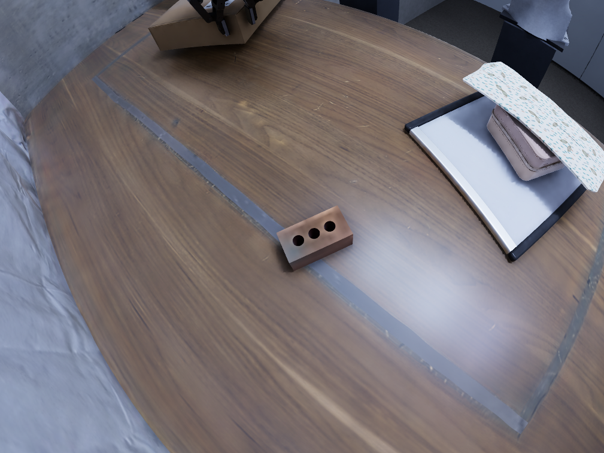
Prompt: Pixel (472, 267) is it farther from camera than pixel (185, 72)? (Y/N)
Response: N

Prompt: Would you say the white patterned slab located at (554, 130) lies more than 18 inches from where the camera is? (Y/N)
Response: N

Prompt: depth of the small red brick located at (332, 224)
Response: 12.0 inches

Prompt: Tell me how much more distant pixel (393, 116) is than pixel (407, 415).
Response: 5.6 inches

Prompt: From where this photo was taken, how far away is pixel (221, 420)?
Response: 10.1 inches

Prompt: Depth of pixel (466, 404) from the viewer?
Response: 9.0 inches

